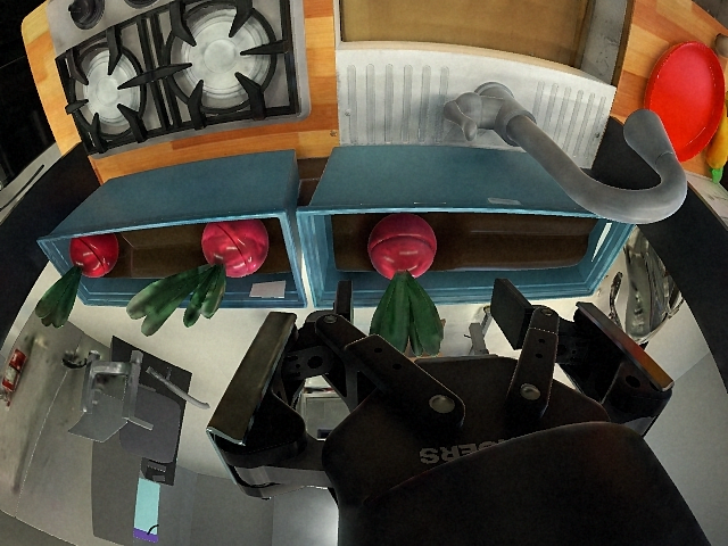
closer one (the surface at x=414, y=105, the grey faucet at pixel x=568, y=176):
The grey faucet at pixel x=568, y=176.
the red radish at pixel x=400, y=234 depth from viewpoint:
22.5 cm.
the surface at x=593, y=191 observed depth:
15.2 cm.
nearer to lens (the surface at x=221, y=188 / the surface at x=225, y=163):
The surface at x=221, y=188.
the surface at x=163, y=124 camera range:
26.9 cm.
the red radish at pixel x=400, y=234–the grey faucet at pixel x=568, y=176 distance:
12.1 cm.
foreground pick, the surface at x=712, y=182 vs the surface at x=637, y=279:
The surface at x=712, y=182.
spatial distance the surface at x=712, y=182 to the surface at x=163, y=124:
80.4 cm.
